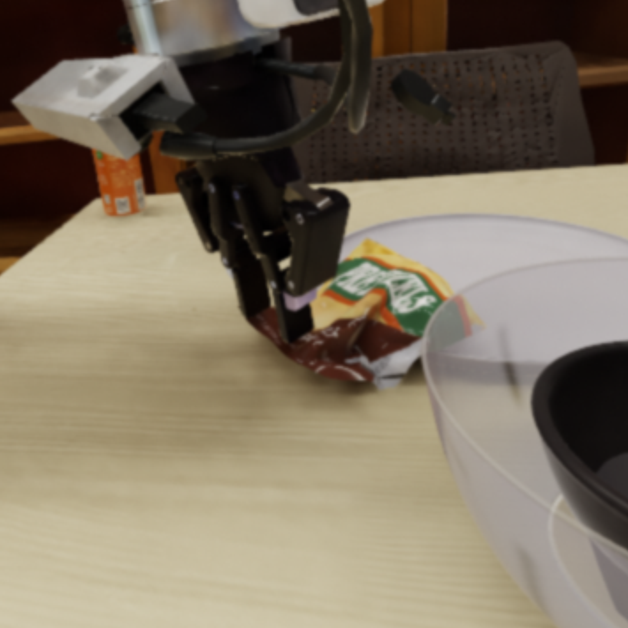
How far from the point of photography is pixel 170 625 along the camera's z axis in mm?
231

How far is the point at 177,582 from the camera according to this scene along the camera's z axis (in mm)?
247

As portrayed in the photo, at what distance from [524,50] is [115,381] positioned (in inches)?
31.98

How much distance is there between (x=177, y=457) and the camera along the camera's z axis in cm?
31.0

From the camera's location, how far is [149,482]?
0.294 metres

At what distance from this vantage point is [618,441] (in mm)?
281

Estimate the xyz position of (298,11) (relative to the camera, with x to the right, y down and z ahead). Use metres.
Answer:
(-0.009, -0.137, 0.237)

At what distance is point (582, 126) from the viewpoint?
88.6 cm

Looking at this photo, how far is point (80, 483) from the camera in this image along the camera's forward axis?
0.292 metres

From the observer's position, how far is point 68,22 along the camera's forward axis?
1.260 meters

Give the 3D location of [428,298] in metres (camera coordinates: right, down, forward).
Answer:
(0.063, -0.014, 0.363)

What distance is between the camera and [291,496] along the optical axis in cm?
29.0

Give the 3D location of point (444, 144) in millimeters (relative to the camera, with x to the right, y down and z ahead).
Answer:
(191, -276, 905)
